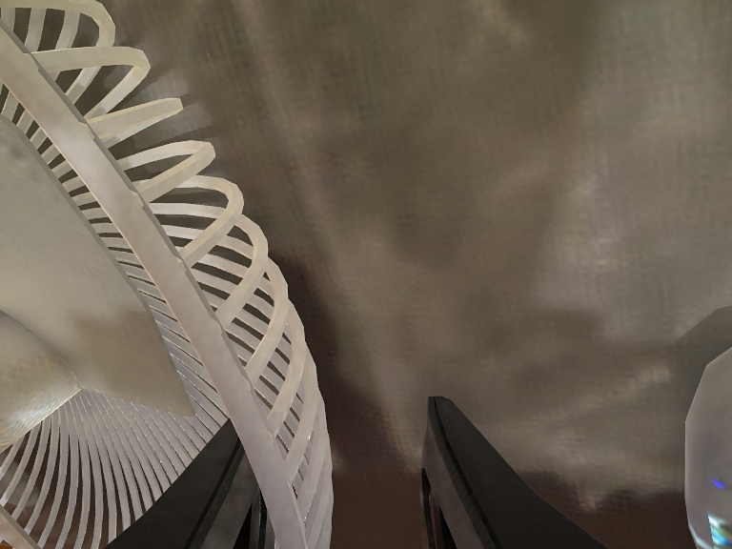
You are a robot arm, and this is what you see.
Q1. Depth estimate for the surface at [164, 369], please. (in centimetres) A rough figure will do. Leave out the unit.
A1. 11

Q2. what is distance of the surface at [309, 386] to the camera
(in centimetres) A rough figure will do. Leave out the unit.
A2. 8

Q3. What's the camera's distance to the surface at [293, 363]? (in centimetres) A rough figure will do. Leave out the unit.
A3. 8

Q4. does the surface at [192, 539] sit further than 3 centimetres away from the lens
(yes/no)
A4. Yes

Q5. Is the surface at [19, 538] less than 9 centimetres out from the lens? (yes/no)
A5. No

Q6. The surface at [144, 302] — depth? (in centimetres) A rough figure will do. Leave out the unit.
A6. 10

